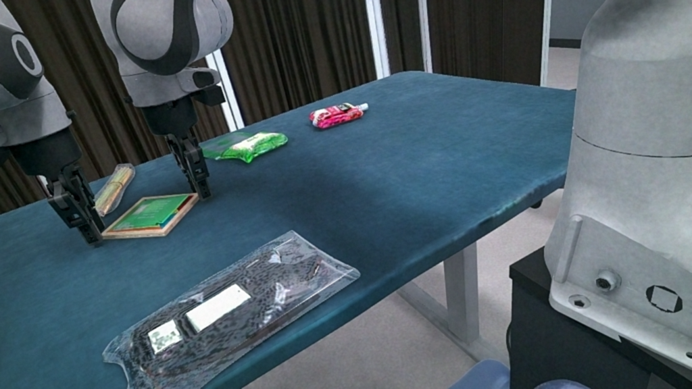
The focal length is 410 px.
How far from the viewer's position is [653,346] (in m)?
0.303

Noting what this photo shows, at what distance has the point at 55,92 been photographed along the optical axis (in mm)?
548

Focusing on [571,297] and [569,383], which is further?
[571,297]

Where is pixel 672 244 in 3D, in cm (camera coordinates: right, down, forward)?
(23.0, 3.5, 28.7)

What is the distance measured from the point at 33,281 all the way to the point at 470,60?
1767mm

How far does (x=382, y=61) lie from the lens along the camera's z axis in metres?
1.415

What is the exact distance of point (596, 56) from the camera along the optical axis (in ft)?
0.947

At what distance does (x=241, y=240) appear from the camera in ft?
1.853

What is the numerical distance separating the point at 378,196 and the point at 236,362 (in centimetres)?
31.0

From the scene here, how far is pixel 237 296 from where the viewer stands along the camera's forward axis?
43.6 centimetres

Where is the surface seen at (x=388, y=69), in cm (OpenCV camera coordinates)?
(14.8, -43.8, 142.5)

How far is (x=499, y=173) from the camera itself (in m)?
0.597

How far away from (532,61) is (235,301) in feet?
6.048

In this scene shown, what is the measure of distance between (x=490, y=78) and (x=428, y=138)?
4.281ft

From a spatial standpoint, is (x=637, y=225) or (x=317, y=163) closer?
(x=637, y=225)

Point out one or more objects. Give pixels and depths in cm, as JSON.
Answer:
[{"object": "clear plastic bag", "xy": [187, 323], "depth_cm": 41.4}, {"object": "green square packet", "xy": [151, 208], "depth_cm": 67.8}, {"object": "tangram puzzle tray", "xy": [113, 234], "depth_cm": 63.3}, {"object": "red pouch", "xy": [334, 113], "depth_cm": 90.4}, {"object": "green snack bag", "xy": [257, 142], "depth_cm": 83.3}]

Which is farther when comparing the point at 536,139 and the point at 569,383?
the point at 536,139

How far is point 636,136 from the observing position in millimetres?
284
